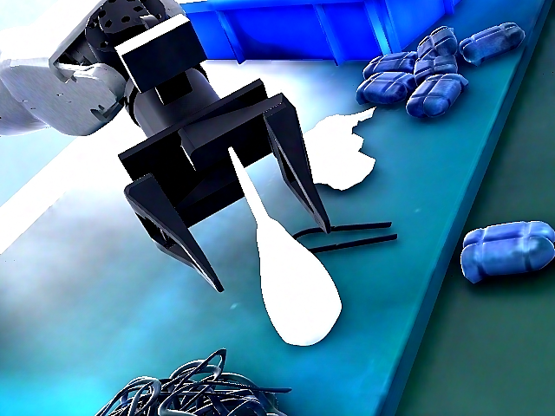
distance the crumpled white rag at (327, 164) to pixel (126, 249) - 176 mm.
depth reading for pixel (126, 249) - 578 mm.
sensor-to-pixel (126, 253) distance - 572 mm.
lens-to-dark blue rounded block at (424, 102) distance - 548 mm.
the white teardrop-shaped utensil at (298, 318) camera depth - 386 mm.
